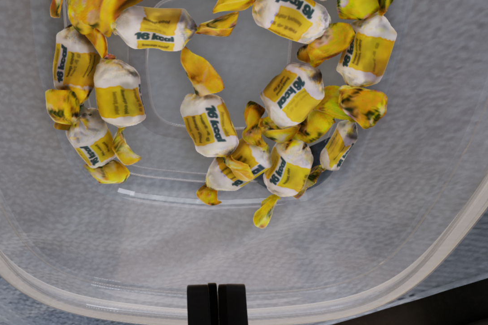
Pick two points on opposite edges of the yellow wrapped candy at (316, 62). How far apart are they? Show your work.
Real span ≈ 5.1 cm
Opposite edges: (262, 134), (346, 23)
Apparent span = sqrt((346 - 262)^2 + (134 - 23)^2) = 139 px
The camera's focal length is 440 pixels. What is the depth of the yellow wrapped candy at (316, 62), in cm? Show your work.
Distance = focal length * real span / apparent span = 440 * 5.1 / 139 = 16.1 cm
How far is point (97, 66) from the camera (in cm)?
15.9
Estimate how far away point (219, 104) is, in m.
0.17
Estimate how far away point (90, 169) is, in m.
0.19
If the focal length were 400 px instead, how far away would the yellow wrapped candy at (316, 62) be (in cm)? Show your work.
Distance = focal length * real span / apparent span = 400 * 5.1 / 139 = 14.7 cm
